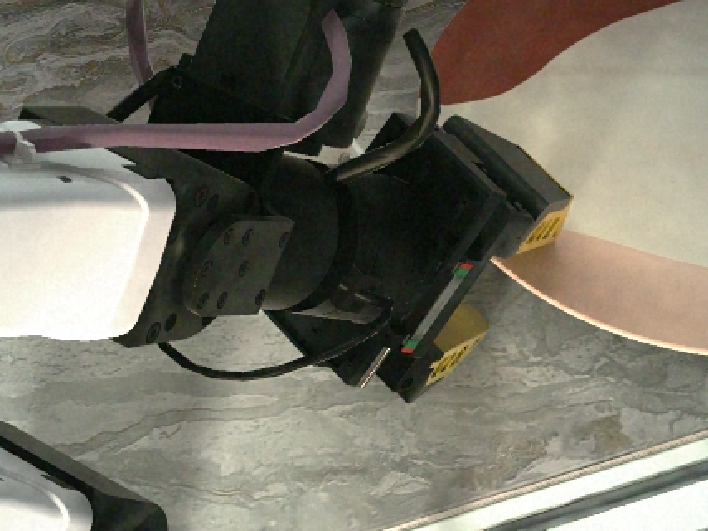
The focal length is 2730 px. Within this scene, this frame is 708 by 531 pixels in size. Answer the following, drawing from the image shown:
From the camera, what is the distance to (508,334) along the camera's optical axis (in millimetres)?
1128

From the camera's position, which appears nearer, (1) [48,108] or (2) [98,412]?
(1) [48,108]

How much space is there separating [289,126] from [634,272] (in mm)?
260

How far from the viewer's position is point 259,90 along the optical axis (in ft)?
3.04

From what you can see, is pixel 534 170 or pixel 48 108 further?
pixel 534 170

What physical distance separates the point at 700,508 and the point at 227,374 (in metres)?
0.21

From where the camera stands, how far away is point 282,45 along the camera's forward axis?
92.3 cm

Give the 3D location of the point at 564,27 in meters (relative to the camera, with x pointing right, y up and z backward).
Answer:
(0.092, 0.104, -1.200)

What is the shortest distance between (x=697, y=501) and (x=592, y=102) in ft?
0.62

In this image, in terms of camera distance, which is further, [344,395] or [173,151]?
[344,395]

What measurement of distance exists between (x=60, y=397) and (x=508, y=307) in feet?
0.62

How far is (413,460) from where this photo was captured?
43.09 inches

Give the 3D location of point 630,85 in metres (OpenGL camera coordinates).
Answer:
(0.119, 0.077, -1.176)

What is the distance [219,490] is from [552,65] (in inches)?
9.53

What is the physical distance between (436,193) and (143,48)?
12.8 centimetres

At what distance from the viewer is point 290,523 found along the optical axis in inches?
42.56

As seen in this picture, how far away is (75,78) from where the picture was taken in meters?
1.23

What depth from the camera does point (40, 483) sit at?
884mm

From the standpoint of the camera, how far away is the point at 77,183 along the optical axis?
0.83 meters

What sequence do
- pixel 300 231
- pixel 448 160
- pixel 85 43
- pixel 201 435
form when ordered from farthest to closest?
pixel 85 43, pixel 201 435, pixel 448 160, pixel 300 231

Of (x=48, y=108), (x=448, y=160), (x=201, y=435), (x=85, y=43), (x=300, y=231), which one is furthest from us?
(x=85, y=43)

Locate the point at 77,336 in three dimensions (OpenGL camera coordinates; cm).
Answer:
(-8.7, -2.2, -85.5)

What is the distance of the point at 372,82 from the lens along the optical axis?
95.9 centimetres
